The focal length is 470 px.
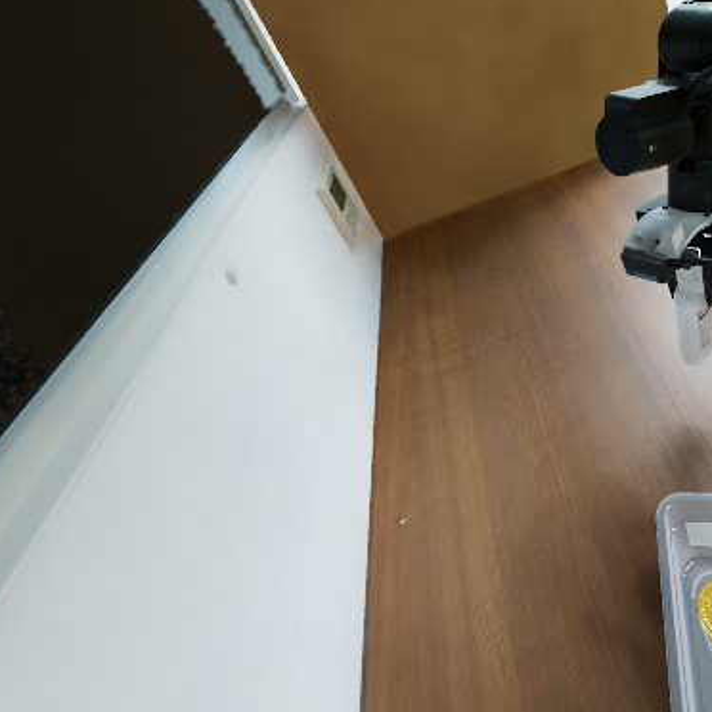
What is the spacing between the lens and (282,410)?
0.571 metres

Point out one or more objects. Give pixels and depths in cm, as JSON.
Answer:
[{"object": "white spray bottle", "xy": [699, 326], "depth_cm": 40.9}]

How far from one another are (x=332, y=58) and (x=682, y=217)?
78.7 cm

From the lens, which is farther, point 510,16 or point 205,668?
point 510,16

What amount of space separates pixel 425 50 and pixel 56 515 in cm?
87.3

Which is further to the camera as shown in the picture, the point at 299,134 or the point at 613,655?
the point at 299,134

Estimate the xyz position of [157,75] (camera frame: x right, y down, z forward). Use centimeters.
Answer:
(-23.0, -34.6, 58.3)

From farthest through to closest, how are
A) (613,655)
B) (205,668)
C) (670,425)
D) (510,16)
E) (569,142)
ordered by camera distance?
(569,142) > (510,16) > (670,425) > (613,655) > (205,668)

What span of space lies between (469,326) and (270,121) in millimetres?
501

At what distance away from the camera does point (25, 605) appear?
1.089 feet

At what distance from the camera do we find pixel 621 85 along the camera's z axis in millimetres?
805

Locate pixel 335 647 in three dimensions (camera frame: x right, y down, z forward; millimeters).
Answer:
(6, 240, 556)

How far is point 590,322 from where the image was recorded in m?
0.666

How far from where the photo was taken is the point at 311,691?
510mm

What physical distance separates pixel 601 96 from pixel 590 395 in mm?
702

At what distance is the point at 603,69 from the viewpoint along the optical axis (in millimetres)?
787

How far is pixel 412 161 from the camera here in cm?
100.3

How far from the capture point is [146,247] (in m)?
0.510
